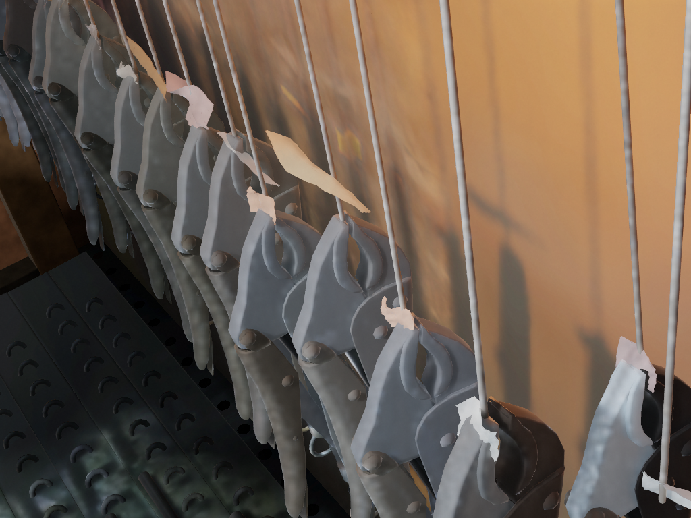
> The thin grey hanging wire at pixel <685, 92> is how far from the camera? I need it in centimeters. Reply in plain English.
The thin grey hanging wire at pixel <685, 92> sits about 21.8 cm away.
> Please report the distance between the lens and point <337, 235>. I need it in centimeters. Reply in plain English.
41.9 cm.
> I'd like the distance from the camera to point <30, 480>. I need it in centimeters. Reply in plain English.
Roughly 108.5 cm.
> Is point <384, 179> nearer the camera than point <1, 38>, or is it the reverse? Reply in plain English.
Point <384, 179> is the nearer one.
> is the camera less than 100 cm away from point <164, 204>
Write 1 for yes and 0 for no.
1
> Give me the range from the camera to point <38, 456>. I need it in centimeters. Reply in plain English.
About 111.0 cm from the camera.
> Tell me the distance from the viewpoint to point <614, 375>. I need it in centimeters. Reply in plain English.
It's about 35.4 cm away.
